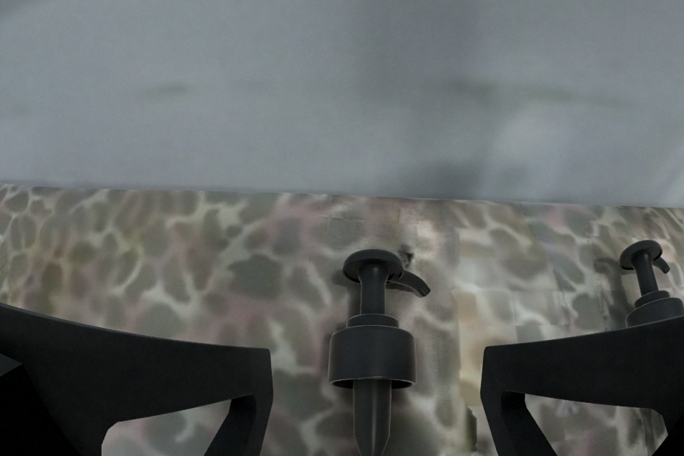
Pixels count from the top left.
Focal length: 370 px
- side shift to align with pixel (645, 411): right by 124 mm
- side shift to align with pixel (287, 318): left by 36 mm
- side shift to align with pixel (463, 432): right by 34 mm
- pixel (645, 411) ahead of fingertips along the gripper's pointing direction: 34 mm
